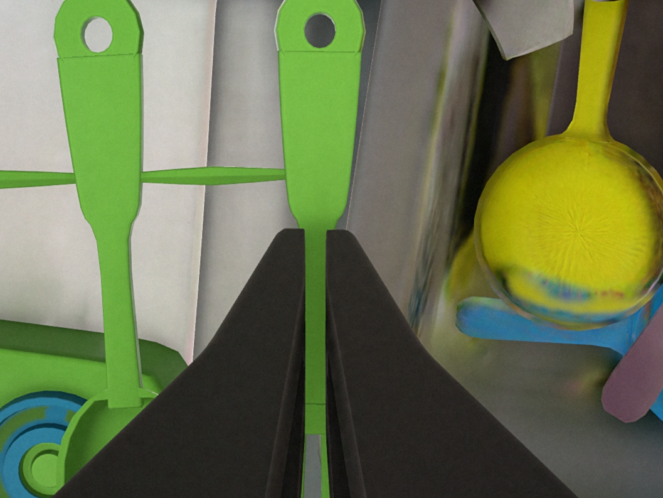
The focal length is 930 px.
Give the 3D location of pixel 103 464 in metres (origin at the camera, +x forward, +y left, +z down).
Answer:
(0.065, 0.016, 0.015)

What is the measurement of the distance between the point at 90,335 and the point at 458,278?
0.080 m

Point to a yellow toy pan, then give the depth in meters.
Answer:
(571, 259), 0.189 meters

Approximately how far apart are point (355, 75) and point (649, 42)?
0.109m

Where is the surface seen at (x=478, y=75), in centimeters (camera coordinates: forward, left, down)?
(19.3, -3.0, -3.6)

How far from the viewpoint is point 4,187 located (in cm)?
11.8

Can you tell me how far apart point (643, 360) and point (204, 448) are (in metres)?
0.149

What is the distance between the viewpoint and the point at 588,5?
196mm

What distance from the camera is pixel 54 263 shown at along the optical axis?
7.69 inches

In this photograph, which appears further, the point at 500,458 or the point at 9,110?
the point at 9,110

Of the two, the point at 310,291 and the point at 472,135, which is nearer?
the point at 310,291

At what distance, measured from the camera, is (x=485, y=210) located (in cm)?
19.8

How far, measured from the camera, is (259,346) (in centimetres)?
8.3

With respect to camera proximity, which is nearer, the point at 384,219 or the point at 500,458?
the point at 500,458

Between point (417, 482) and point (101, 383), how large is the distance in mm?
131

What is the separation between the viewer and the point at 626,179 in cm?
18.8

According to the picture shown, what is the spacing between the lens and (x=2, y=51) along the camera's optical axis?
189mm

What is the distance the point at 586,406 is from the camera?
20.7cm
